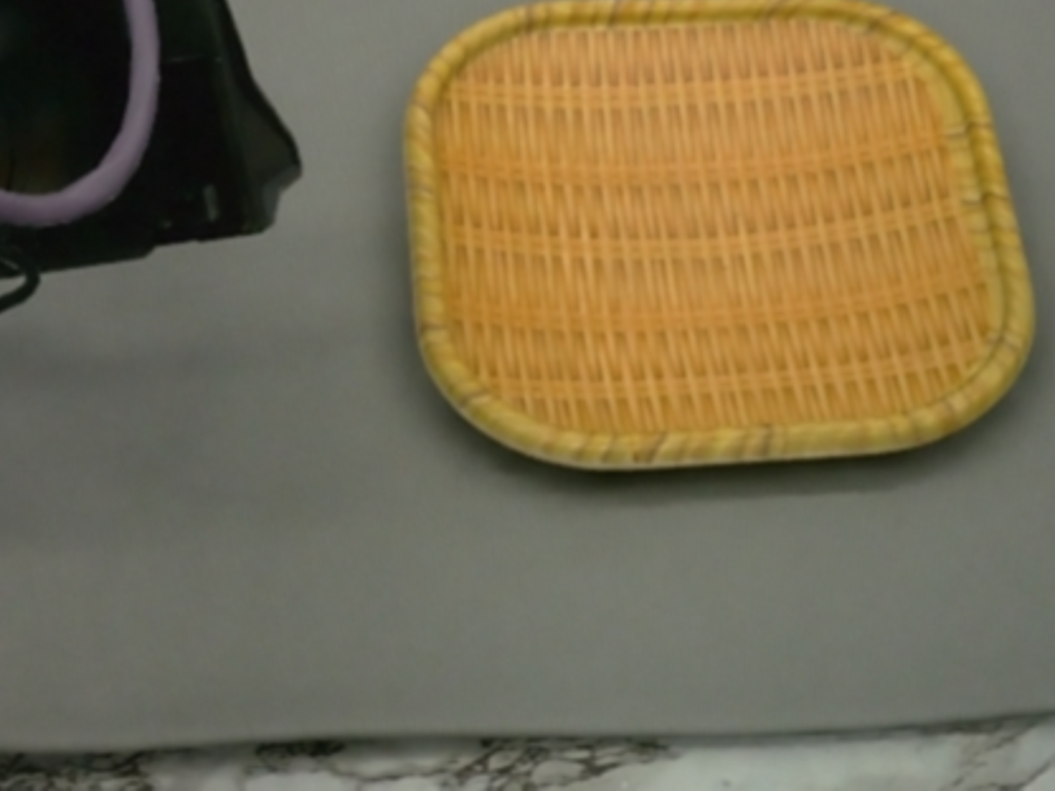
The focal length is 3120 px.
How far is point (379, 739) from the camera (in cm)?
91.8
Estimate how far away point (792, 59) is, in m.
1.095
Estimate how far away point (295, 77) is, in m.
1.087
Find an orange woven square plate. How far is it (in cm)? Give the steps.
Location: (830, 199)
Edges: (411, 246), (1011, 207)
Size in pixels = √((1011 - 411)² + (246 - 207)²) = 601 px
Actual size ≈ 19.9 cm
Depth = focal length · actual size / size in pixels = 3120 · 19.9 / 601 = 103.3 cm
